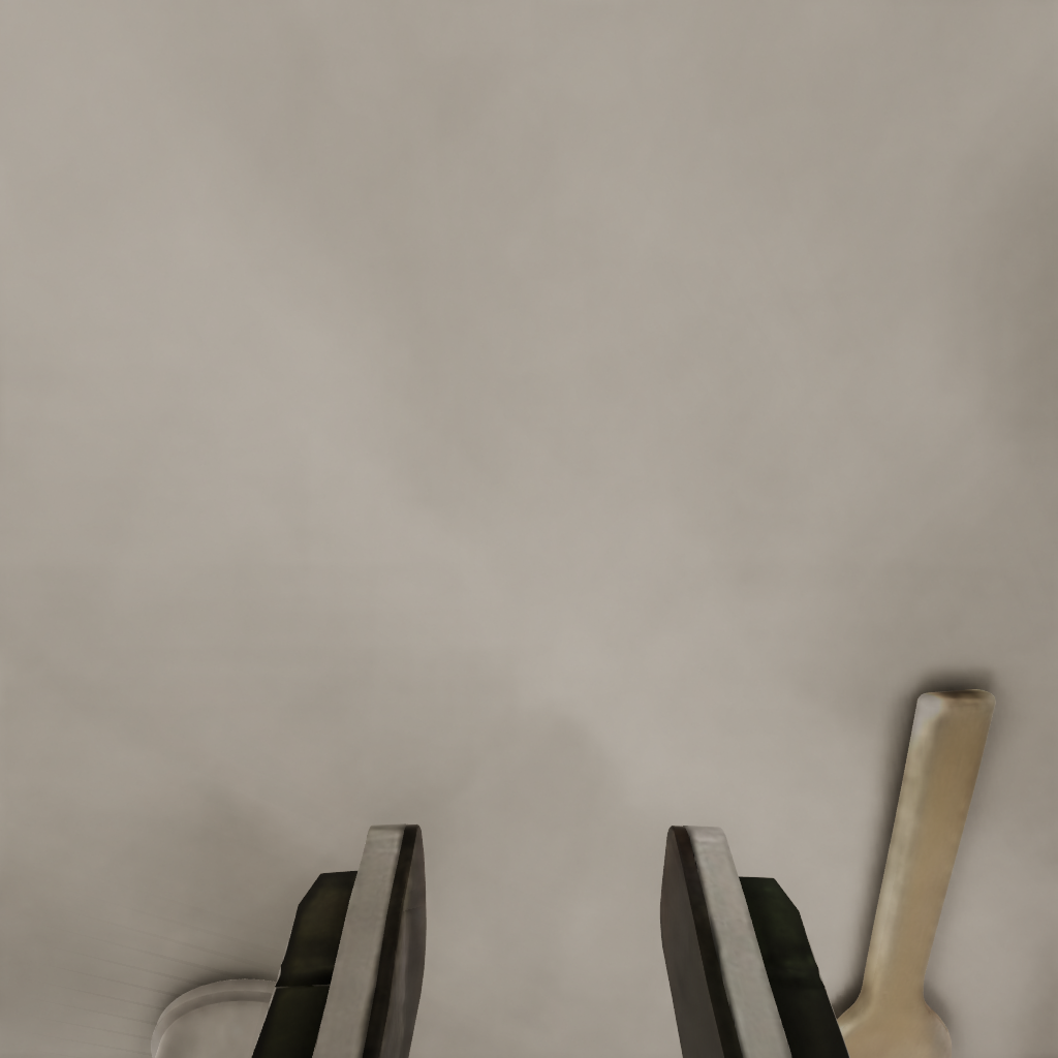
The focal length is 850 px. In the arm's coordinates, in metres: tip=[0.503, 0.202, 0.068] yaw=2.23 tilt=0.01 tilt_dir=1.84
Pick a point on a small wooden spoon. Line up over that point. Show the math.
Small wooden spoon: at (928, 823)
Where the gripper would land: (536, 682)
Gap right in the image: about 0.075 m
Gap up in the image: about -0.029 m
Image right, in the arm's axes = (cos(yaw), sin(yaw)) = (cos(2.23), sin(2.23)) = (-0.612, 0.790)
Image up, in the arm's axes = (-sin(yaw), cos(yaw)) = (-0.790, -0.612)
Move = gap right * image right + gap up * image up = 0.075 * (-0.612, 0.790) + (-0.029) * (-0.790, -0.612) = (-0.023, 0.077) m
Target = tip + move = (0.503, 0.202) + (-0.023, 0.077) = (0.480, 0.279) m
Length of the move = sqrt((-0.023)^2 + 0.077^2) = 0.080 m
Lined up already (within 0.02 m)? 0.080 >= 0.02, so no
